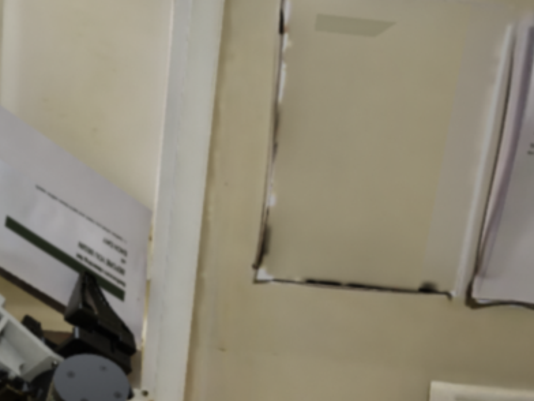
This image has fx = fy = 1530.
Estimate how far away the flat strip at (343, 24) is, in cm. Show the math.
Actual span ≈ 6.4 cm
Edges: (316, 22), (386, 29)
Span in pixels = √((386 - 316)² + (29 - 22)²) = 70 px
Distance from the camera = focal length · actual span / span in pixels = 1530 · 6.4 / 70 = 139.9 cm
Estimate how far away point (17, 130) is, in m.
1.313
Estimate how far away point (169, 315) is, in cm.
137.4
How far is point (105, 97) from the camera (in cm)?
139.7
